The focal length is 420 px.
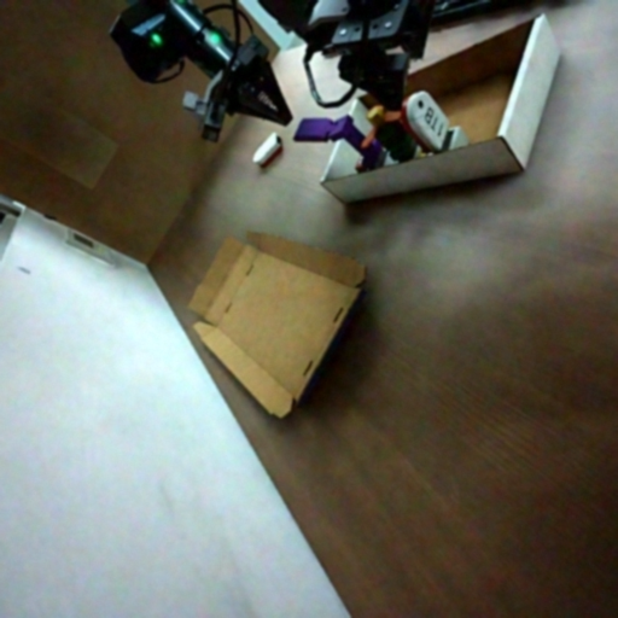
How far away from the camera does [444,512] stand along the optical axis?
0.388m

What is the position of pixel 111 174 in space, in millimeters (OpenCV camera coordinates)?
(-589, -402, 1253)

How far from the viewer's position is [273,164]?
3.290 feet

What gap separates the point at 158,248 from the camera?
139.5 centimetres

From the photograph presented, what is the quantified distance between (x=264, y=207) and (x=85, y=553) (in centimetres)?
75.5

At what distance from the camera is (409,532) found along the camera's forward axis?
403mm

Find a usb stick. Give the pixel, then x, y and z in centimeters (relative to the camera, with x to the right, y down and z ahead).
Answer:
[426,129], at (14.3, -21.7, 50.8)

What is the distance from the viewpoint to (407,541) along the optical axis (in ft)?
1.316

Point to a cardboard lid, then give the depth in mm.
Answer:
(296, 315), 677 mm

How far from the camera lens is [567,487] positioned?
1.080 feet

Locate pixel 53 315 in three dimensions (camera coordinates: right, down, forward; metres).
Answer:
(-0.390, 0.010, 0.641)

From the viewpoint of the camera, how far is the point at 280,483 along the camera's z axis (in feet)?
1.810

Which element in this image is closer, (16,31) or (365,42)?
(365,42)

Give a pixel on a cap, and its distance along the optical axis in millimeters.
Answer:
(269, 147), 992 millimeters

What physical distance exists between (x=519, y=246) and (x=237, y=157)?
3.126ft

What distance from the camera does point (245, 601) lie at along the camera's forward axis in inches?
13.82

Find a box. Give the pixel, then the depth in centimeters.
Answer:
(495, 101), 55.6 centimeters

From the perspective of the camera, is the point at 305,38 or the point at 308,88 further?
the point at 308,88

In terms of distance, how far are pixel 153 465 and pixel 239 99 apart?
1.571ft

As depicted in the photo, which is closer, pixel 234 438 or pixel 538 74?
pixel 538 74

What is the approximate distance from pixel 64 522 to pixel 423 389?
13.70 inches
